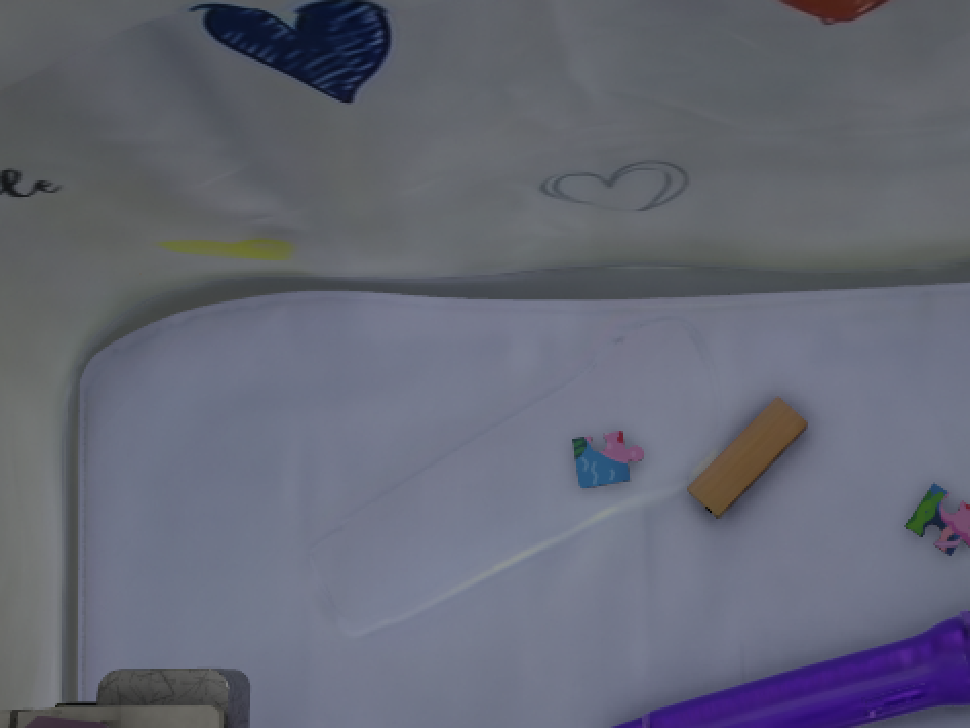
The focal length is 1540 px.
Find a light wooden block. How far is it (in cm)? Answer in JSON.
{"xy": [780, 425], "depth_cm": 88.0}
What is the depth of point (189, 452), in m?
0.931
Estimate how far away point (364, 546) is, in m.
0.907
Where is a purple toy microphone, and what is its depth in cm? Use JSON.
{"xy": [917, 681], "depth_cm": 81.4}
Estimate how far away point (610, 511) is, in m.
0.896
